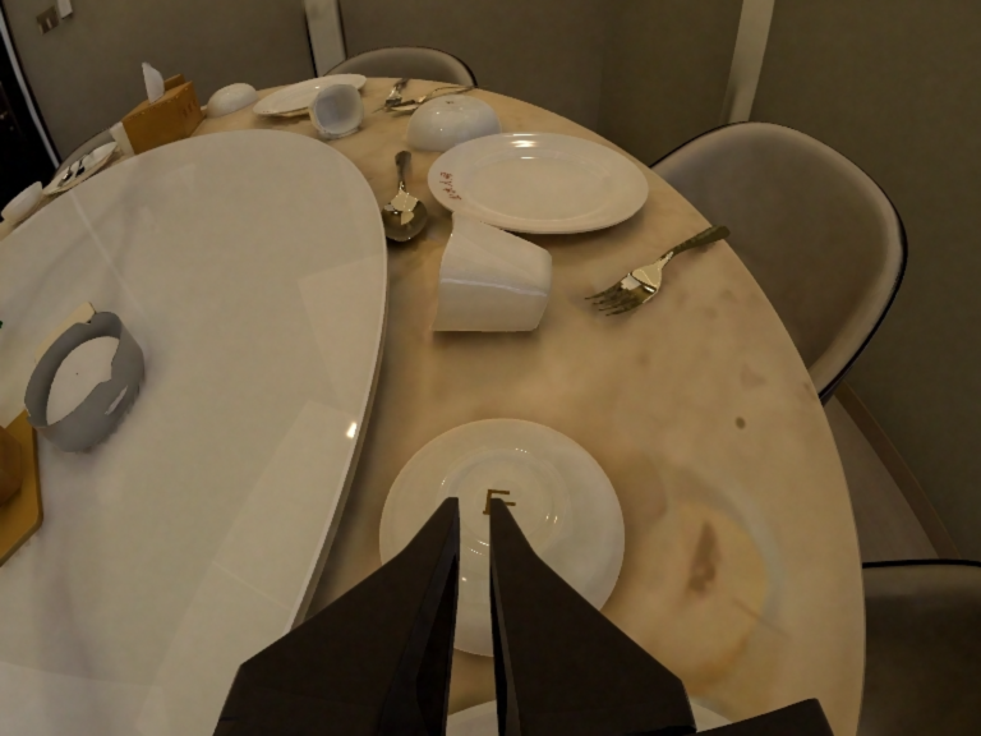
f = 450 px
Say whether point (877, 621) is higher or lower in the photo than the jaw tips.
In the photo, point (877, 621) appears lower than the jaw tips.
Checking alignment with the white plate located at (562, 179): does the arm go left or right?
Going by the photo, right.
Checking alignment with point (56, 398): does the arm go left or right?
Going by the photo, left.
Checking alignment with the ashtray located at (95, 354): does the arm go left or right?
Going by the photo, left.
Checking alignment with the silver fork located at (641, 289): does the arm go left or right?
Going by the photo, right.
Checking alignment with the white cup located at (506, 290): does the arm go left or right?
Going by the photo, right.
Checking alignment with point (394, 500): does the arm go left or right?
Going by the photo, left.
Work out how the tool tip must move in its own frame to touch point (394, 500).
The fingertips will meet point (394, 500) after a gripper-frame move of 3.8 cm left, 4.7 cm down and 6.0 cm forward.
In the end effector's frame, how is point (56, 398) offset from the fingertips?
In the gripper frame, the offset from the fingertips to point (56, 398) is 29.1 cm left, 2.1 cm down and 9.2 cm forward.
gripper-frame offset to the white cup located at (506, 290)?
You'd move 1.3 cm right, 2.0 cm up and 15.9 cm forward.
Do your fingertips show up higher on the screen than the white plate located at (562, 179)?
No.
